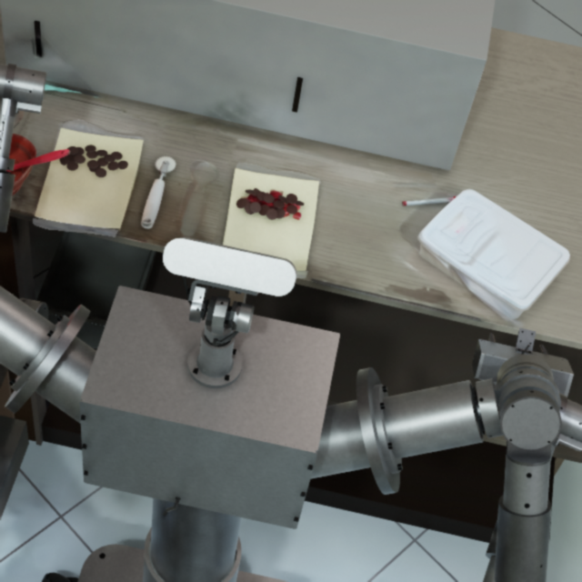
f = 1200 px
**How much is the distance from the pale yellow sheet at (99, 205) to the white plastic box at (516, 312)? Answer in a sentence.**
The Euclidean distance from the pale yellow sheet at (99, 205) to the white plastic box at (516, 312) measures 0.80m.

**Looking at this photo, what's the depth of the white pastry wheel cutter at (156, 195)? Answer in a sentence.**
The estimated depth of the white pastry wheel cutter at (156, 195) from the camera is 2.27m.

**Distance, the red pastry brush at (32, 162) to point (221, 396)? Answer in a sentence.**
The vector from the red pastry brush at (32, 162) to point (221, 396) has a length of 0.92m.

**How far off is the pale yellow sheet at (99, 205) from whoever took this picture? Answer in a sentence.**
From the lens, the pale yellow sheet at (99, 205) is about 2.27m away.

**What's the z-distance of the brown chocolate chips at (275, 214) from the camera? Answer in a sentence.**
Looking through the camera, the brown chocolate chips at (275, 214) is about 2.28m away.

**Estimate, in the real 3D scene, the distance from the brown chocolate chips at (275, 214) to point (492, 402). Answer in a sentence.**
The distance of the brown chocolate chips at (275, 214) from point (492, 402) is about 0.87m.

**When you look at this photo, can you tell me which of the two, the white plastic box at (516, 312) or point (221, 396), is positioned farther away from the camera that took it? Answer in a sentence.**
Between point (221, 396) and the white plastic box at (516, 312), the one that lies farther from the camera is the white plastic box at (516, 312).

